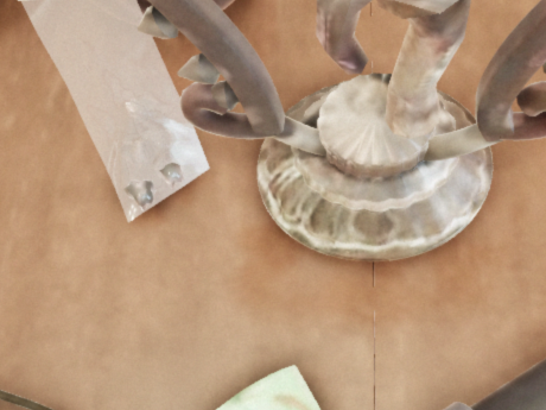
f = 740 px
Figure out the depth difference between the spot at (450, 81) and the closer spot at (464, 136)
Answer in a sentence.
The difference in camera distance, the spot at (450, 81) minus the spot at (464, 136), is 6.1 centimeters.
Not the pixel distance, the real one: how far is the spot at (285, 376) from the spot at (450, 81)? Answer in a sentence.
From the spot at (285, 376) to the spot at (450, 81) it is 13.1 centimeters.
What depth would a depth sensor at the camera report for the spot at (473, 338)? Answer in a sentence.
The spot at (473, 338) appears at a camera distance of 24.4 centimeters.
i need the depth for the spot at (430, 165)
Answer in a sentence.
The spot at (430, 165) appears at a camera distance of 24.1 centimeters.
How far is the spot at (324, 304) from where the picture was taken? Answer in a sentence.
The distance from the camera to the spot at (324, 304) is 25.4 centimeters.
